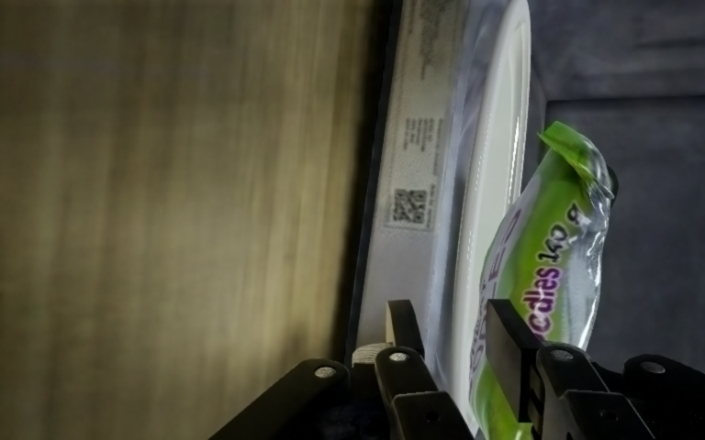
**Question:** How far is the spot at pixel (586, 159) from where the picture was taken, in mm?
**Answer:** around 210 mm

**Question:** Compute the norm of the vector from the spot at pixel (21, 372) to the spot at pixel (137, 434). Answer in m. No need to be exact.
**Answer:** around 0.04 m

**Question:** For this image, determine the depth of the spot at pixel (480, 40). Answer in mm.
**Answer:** around 265 mm

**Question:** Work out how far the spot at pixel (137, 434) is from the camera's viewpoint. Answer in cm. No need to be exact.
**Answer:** around 15 cm

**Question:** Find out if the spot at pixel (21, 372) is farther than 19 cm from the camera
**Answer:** no

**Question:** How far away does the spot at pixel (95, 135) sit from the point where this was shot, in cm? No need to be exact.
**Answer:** around 13 cm

